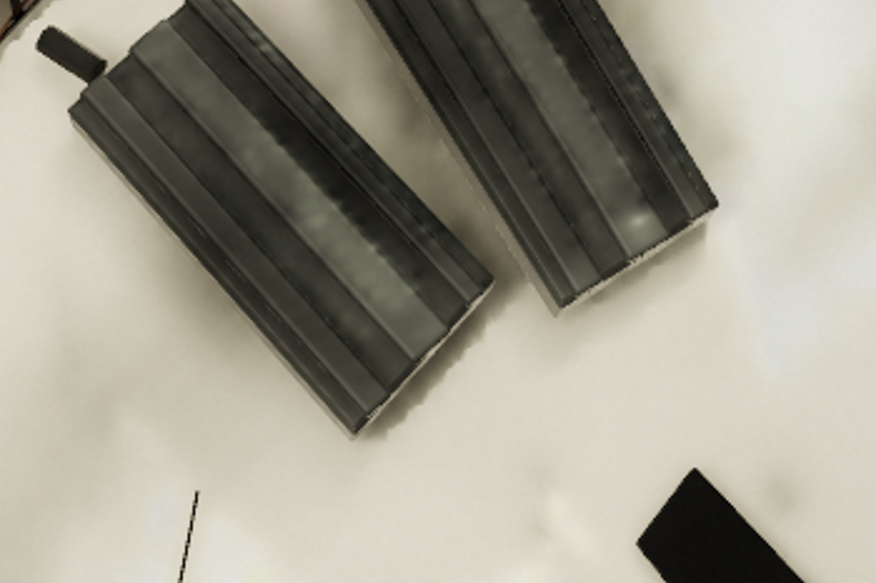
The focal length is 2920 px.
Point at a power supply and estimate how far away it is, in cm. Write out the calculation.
Pixel: (514, 96)
Opposite edges: (435, 132), (610, 23)
Size in pixels = √((610 − 435)² + (132 − 23)²) = 206 px
True size ≈ 11.9 cm
Distance = focal length × true size ÷ size in pixels = 2920 × 11.9 ÷ 206 = 168.7 cm
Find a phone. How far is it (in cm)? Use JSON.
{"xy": [702, 544], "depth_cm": 167.1}
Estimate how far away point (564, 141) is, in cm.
166.6
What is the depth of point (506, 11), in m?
1.680
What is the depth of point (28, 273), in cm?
169.0
